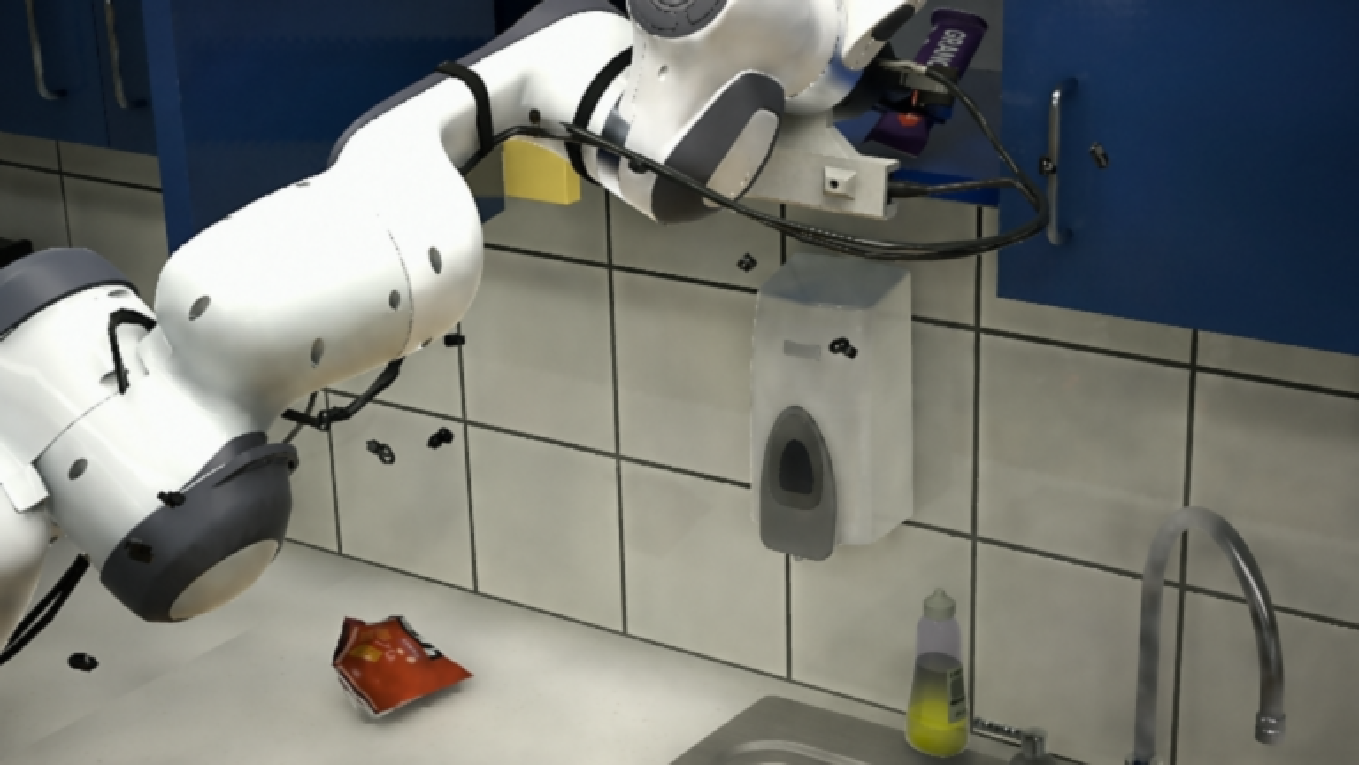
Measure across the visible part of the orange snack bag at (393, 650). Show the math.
Actual size ≈ 8.8 cm
Edges: (380, 620), (415, 699)
Apparent size = sqrt((415 - 380)^2 + (699 - 620)^2) = 86 px
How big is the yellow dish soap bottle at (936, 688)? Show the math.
Actual size ≈ 13.0 cm
Edges: (936, 622), (936, 756)
Apparent size = 756 - 622 = 134 px
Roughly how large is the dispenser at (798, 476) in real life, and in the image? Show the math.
Actual size ≈ 14.7 cm
Edges: (798, 405), (798, 561)
Apparent size = 561 - 405 = 156 px
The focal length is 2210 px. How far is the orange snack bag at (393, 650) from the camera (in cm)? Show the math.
Depth = focal length * actual size / apparent size = 2210 * 8.8 / 86 = 226.1 cm
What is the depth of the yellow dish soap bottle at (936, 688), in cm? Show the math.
Depth = focal length * actual size / apparent size = 2210 * 13.0 / 134 = 214.4 cm
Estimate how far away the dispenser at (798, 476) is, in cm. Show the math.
Depth = focal length * actual size / apparent size = 2210 * 14.7 / 156 = 208.2 cm
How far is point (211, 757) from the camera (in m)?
2.105
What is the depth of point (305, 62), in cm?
143.2
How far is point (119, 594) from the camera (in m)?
1.153
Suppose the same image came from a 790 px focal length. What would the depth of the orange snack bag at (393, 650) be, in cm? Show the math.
Depth = focal length * actual size / apparent size = 790 * 8.8 / 86 = 80.8 cm
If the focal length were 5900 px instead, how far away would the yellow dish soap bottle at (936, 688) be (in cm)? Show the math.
Depth = focal length * actual size / apparent size = 5900 * 13.0 / 134 = 572.4 cm
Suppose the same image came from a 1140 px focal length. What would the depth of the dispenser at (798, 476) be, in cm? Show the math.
Depth = focal length * actual size / apparent size = 1140 * 14.7 / 156 = 107.4 cm
